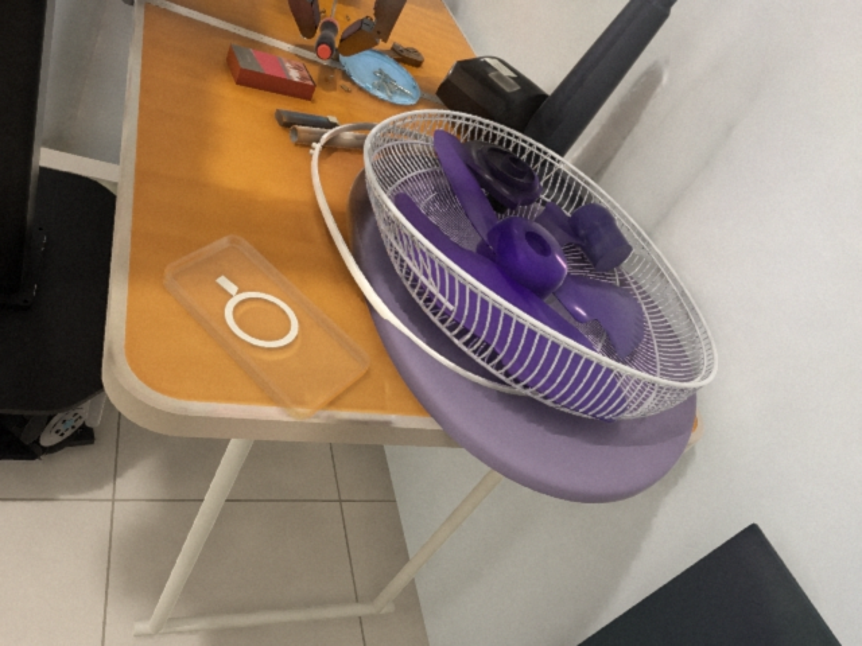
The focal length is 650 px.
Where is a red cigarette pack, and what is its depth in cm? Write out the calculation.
Location: (241, 69)
Opposite edges: (226, 62), (316, 86)
Apparent size = √((316 − 226)² + (86 − 62)²) = 93 px
Physical size ≈ 10.6 cm
Depth = focal length × physical size / apparent size = 650 × 10.6 / 93 = 74.1 cm
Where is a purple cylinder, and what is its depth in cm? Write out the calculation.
Location: (600, 234)
Opposite edges: (578, 207), (618, 266)
Apparent size = √((618 − 578)² + (266 − 207)²) = 71 px
Physical size ≈ 8.7 cm
Depth = focal length × physical size / apparent size = 650 × 8.7 / 71 = 79.6 cm
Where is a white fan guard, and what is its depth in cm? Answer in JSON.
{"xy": [372, 183], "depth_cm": 55.2}
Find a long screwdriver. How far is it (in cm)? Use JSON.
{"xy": [332, 31], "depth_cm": 85.0}
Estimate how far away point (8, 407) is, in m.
0.833
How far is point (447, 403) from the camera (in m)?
0.520
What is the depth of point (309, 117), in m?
0.747
